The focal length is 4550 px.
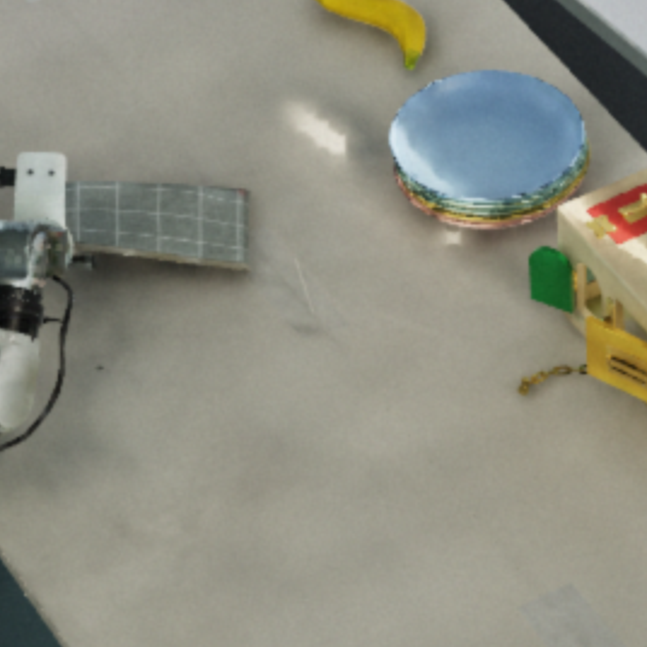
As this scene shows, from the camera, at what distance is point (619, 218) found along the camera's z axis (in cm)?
430.0

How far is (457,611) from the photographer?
13.575ft

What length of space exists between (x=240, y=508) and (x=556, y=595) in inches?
12.47

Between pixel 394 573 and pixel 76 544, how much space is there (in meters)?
0.30

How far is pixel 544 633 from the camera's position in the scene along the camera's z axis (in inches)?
161.87

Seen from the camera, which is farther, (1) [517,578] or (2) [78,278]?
(2) [78,278]

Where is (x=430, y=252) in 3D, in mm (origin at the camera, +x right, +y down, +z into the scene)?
(106, -70, 4485)

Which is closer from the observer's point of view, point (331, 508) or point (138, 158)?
point (331, 508)

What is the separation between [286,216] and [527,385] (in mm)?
350

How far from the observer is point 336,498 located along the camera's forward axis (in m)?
4.25

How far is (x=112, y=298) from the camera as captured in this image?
446.8 cm

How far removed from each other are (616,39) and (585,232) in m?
1.01

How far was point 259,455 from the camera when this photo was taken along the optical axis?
169.23 inches

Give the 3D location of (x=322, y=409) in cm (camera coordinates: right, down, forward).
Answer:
(-0.1, 8.2, 433.7)

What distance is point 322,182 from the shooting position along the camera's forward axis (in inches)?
179.92

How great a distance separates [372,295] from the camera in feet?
14.59

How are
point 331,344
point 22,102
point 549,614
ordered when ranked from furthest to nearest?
1. point 22,102
2. point 331,344
3. point 549,614

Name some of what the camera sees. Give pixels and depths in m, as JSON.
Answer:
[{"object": "grey plaid pouch", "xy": [172, 213], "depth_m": 4.501}, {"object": "yellow banana", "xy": [389, 20], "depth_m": 4.705}, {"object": "blue plate", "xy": [544, 131], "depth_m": 4.537}]
